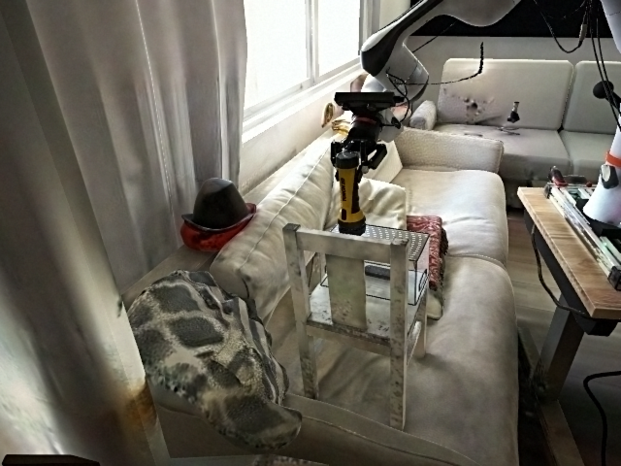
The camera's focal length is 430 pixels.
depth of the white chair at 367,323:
98 centimetres
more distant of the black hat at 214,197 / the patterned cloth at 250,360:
the black hat
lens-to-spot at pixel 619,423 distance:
146 centimetres
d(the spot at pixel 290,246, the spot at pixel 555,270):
75 centimetres
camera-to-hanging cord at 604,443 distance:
101 centimetres
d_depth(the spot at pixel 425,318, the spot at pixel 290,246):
28 centimetres
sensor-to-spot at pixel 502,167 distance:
264 centimetres
